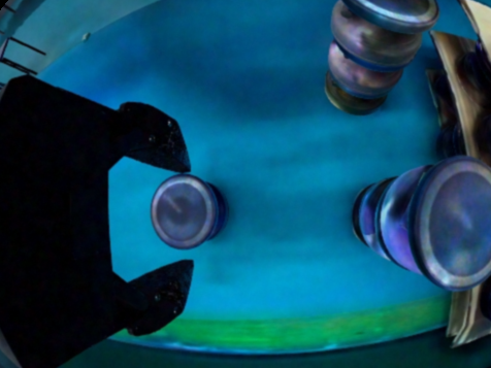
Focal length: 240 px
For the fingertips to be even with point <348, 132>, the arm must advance 2.4cm.
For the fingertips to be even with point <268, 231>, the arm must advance 2.4cm.
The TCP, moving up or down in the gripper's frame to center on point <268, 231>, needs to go 1.4cm down.
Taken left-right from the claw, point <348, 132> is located 13.9cm right.
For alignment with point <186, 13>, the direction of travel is left.
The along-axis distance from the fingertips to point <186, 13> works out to 2.3cm.
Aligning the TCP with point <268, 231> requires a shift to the right.
